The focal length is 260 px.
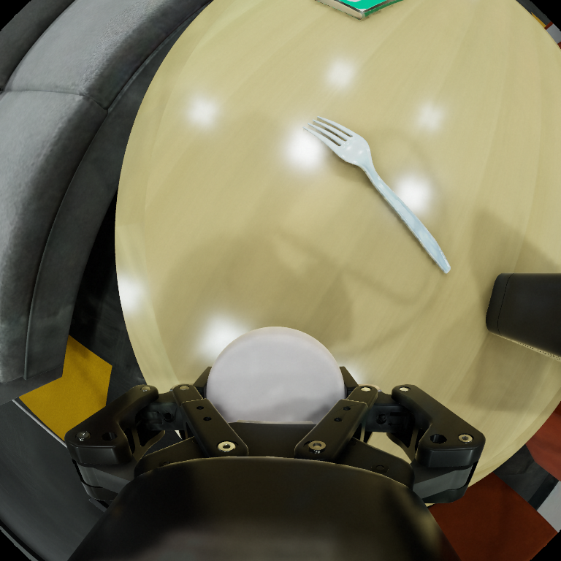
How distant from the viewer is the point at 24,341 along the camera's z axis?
1.296 feet

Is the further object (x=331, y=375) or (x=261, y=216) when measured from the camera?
(x=261, y=216)

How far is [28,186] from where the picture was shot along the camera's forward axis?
302 mm

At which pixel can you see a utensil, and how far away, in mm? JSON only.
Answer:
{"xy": [353, 147], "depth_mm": 161}

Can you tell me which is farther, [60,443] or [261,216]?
[60,443]

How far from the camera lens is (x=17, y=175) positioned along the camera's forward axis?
296mm

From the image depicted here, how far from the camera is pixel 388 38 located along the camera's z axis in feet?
0.571

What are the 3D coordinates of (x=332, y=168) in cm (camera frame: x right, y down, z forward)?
(3.9, -8.3, 17.7)

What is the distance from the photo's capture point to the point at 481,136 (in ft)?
0.573

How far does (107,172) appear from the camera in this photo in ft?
1.602

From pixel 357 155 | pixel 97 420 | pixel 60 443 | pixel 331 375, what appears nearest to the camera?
pixel 97 420

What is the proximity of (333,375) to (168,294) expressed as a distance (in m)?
0.130

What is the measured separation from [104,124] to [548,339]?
29.00 inches

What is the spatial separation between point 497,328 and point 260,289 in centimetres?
19.9

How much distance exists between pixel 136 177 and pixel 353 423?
0.221m

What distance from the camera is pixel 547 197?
174 mm

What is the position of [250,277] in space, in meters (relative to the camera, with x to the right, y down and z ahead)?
(-0.021, -0.002, 0.179)

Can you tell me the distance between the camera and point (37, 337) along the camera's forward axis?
440 mm
